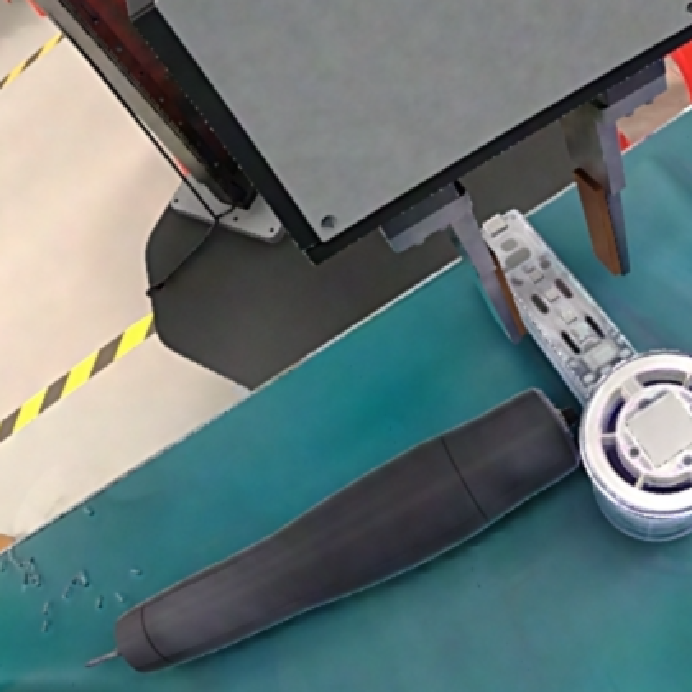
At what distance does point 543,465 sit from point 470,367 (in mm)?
72

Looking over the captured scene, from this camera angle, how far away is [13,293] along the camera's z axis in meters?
1.477

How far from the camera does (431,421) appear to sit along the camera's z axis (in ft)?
0.976

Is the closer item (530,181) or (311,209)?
(311,209)

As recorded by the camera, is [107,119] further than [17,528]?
Yes

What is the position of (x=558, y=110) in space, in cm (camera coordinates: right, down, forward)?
(5.8, -6.3, 17.3)

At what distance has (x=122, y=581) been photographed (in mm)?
316

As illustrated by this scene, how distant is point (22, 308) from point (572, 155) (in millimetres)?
1468

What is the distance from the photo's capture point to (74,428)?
1268mm

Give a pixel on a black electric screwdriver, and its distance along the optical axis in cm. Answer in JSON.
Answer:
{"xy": [283, 564], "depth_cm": 25.6}

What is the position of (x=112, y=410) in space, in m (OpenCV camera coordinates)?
(-0.442, 0.123, 1.253)

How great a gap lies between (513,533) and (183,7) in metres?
0.227

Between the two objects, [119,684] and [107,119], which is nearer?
[119,684]

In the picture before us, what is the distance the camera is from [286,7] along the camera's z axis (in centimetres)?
13.3

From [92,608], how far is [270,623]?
112mm

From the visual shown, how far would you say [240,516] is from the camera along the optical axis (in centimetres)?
30.9

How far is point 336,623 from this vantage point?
0.277 metres

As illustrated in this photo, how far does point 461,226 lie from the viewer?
0.201 meters
